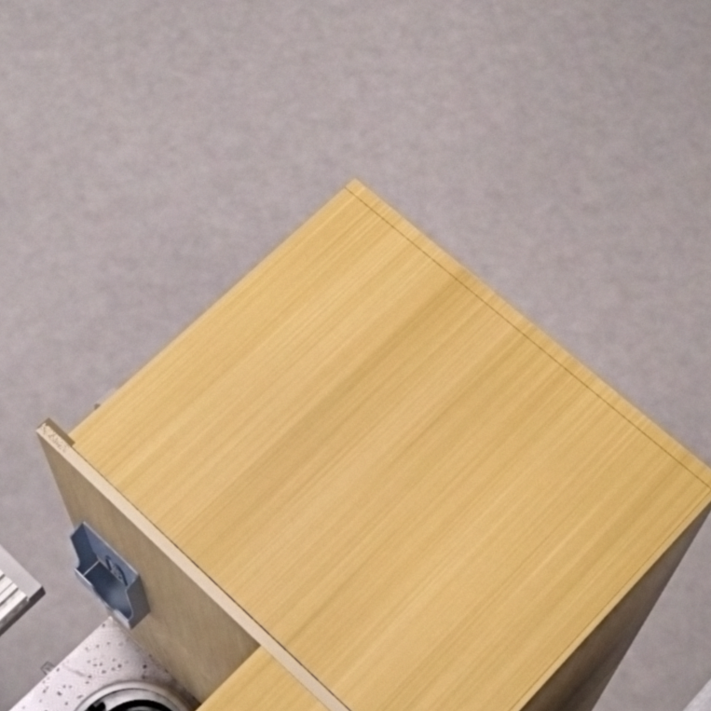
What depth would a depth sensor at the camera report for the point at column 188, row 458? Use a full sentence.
The z-distance from the camera to the point at column 188, row 458 is 4.0 ft.
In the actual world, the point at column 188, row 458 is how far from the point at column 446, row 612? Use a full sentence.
Measured point to point, the point at column 188, row 458 and the point at column 446, row 612 are 0.7 ft apart.
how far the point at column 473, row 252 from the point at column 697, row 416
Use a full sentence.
The point at column 473, row 252 and the point at column 697, row 416 are 1.3 ft apart.
